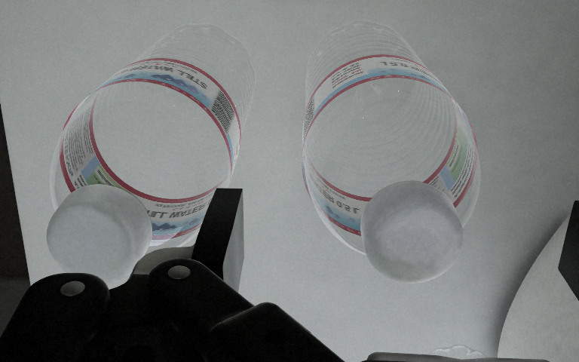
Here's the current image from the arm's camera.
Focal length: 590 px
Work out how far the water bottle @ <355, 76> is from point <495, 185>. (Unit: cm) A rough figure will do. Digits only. 19
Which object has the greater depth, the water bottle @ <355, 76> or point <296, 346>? water bottle @ <355, 76>
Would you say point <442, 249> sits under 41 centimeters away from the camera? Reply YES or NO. YES
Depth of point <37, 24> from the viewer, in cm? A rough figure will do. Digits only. 34
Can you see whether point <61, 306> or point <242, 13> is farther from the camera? point <242, 13>
